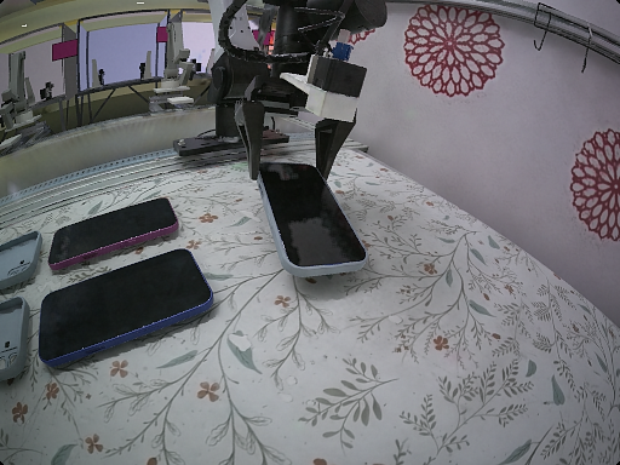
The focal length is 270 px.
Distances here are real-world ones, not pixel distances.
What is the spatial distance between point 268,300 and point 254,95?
19.3 centimetres

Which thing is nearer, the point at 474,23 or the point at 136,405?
the point at 136,405

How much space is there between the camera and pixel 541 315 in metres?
0.20

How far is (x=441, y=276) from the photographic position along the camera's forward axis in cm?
24.1

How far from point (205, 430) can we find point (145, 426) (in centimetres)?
3.5

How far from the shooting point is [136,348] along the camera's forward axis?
13.8 centimetres

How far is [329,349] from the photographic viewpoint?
165mm

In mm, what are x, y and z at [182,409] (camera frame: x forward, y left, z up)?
(114, 72, -100)

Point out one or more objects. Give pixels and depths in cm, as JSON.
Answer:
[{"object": "black phone", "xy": [311, 201], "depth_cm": 25.3}]

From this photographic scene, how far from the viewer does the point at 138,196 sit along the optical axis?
28.7cm

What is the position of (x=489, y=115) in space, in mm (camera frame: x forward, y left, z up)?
(352, -310, 201)

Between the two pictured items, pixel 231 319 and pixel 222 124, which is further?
pixel 222 124

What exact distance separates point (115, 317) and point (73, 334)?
37mm

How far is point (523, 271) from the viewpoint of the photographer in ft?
0.87

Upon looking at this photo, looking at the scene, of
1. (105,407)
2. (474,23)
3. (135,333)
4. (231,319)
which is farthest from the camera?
(474,23)

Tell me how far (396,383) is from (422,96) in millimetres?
499

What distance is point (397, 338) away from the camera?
177mm

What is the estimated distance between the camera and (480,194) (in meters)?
0.41
